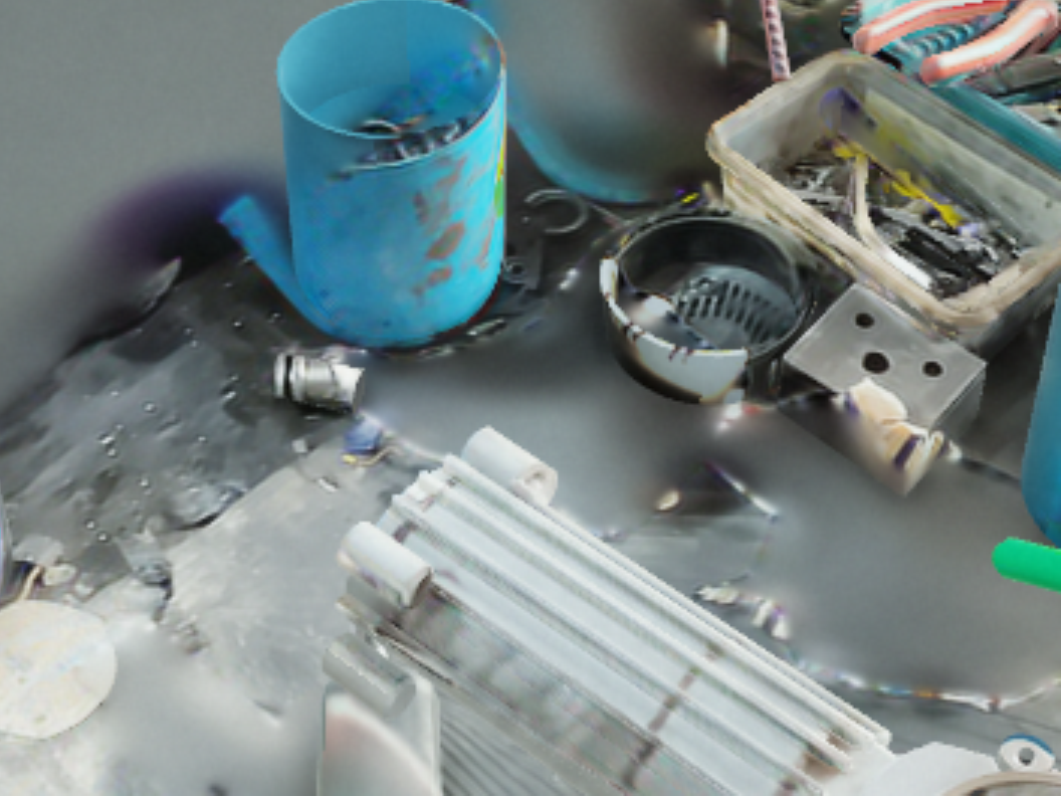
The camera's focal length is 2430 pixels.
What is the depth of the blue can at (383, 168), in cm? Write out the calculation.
Actual size ≈ 10.0 cm
Opposite edges: (287, 168), (505, 168)
Size in the image = 505 − 287 = 218 px
Distance = focal length × actual size ÷ size in the image = 2430 × 10.0 ÷ 218 = 111.5 cm
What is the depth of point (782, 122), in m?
1.185
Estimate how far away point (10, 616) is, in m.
1.036
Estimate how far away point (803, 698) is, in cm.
69.2
